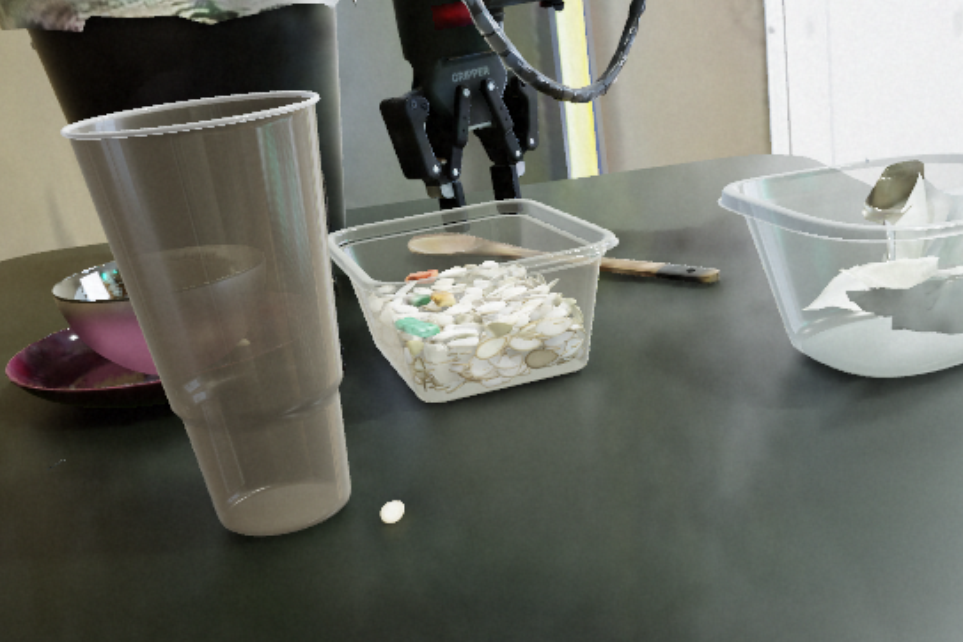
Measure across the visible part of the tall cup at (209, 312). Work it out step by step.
Actual size ≈ 18.3 cm
Endpoints: (188, 101), (231, 529)
Apparent size = √((231 − 188)² + (529 − 101)²) = 430 px
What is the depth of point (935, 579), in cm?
43.6
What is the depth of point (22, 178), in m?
1.326
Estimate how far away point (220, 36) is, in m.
0.901
